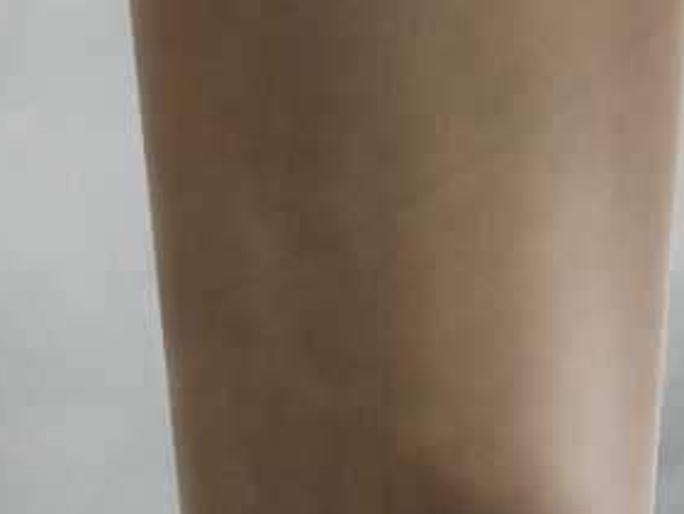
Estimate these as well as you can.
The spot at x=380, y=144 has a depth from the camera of 6 centimetres.
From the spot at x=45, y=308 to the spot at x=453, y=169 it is 11 centimetres.
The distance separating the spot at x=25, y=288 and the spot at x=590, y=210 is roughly 11 centimetres.
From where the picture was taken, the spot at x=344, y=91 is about 6 centimetres away.
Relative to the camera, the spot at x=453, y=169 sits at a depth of 6 centimetres.
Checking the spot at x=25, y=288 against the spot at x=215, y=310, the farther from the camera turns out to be the spot at x=25, y=288.
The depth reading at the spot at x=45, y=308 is 16 centimetres.
